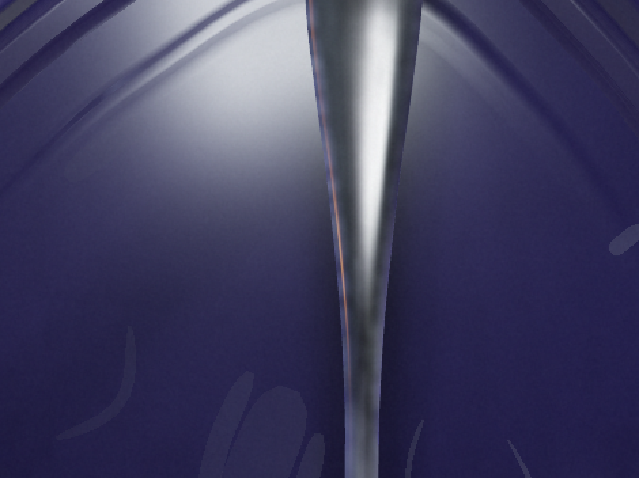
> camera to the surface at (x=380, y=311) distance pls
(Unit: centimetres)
19.8 centimeters
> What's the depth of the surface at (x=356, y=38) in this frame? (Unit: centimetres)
19.4 centimeters
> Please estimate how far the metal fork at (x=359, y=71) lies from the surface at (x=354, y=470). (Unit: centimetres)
6.7 centimeters
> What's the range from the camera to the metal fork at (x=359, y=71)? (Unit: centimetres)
19.5 centimeters
